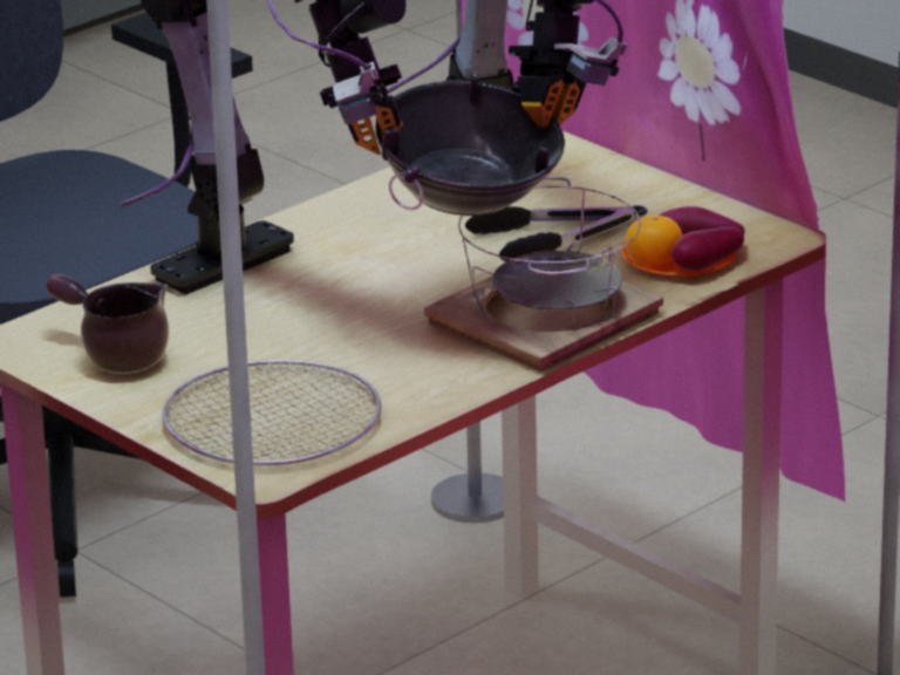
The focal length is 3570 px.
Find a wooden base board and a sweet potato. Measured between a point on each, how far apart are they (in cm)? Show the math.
Wooden base board: pixel (541, 347), depth: about 444.3 cm
Sweet potato: pixel (706, 243), depth: about 463.6 cm
Offset across the image: about 25.6 cm
Depth offset = 463.6 - 444.3 = 19.3 cm
Total distance = sqrt(offset across the image^2 + depth offset^2) = sqrt(25.6^2 + 19.3^2) = 32.1 cm
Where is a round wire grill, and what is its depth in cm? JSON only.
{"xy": [300, 362], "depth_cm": 445.1}
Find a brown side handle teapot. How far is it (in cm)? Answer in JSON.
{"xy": [108, 326], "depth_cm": 441.5}
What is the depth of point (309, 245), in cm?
477.8
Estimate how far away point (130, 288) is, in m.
4.492
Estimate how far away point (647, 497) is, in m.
5.643
